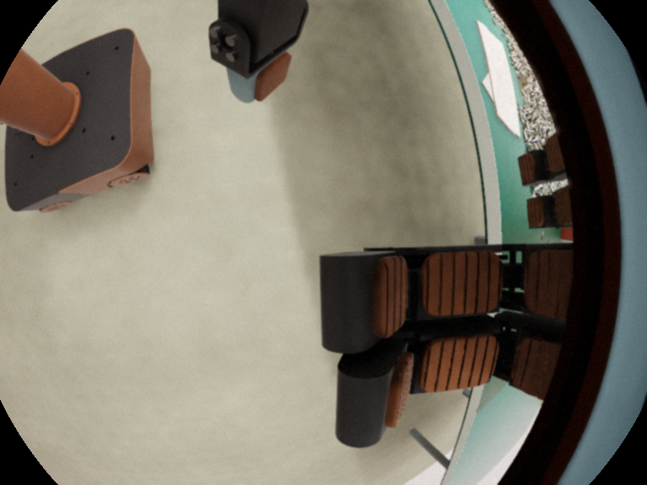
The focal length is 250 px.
How far is the surface at <236, 173> from me, looking through this camera? Answer in inches.
Answer: 32.7 inches
Say whether the whitish folded sheet at pixel <494, 53> is located less than 5 inches from the camera that shot this. Answer yes or no.
Answer: no
how far is it the whitish folded sheet at pixel <494, 53> to the surface at <561, 301>
Answer in inches.
Answer: 17.5 inches
what depth is the surface at <237, 68> at
Answer in inches.
Answer: 2.5 inches
From this vantage point, how far off is the surface at <309, 435>? Answer in inches.
Answer: 44.6 inches
